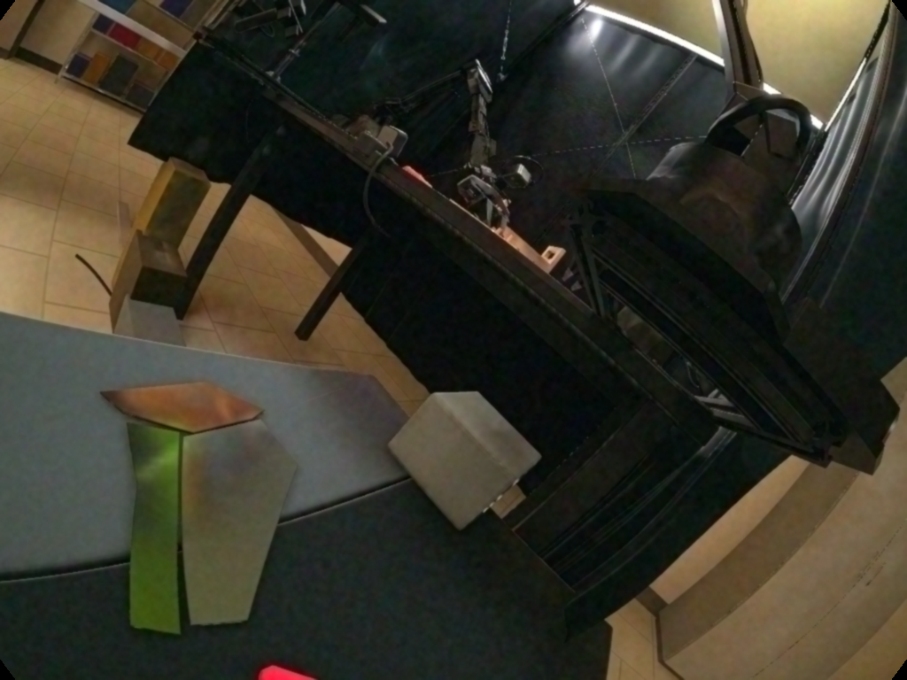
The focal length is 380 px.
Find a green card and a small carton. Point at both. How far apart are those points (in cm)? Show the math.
Green card: at (158, 448), depth ~ 18.6 cm
Small carton: at (490, 459), depth ~ 34.7 cm
Gap in the image plane ~ 22.7 cm
Depth gap = 34.7 - 18.6 = 16.1 cm
Straight-line distance = sqrt(gap in the image plane**2 + depth gap**2) = sqrt(22.7**2 + 16.1**2) = 27.8 cm
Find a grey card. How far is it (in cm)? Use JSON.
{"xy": [220, 527], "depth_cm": 18.0}
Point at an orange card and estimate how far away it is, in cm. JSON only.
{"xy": [213, 405], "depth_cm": 25.7}
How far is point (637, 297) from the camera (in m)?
0.216
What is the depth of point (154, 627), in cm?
10.1
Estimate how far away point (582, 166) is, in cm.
118.9
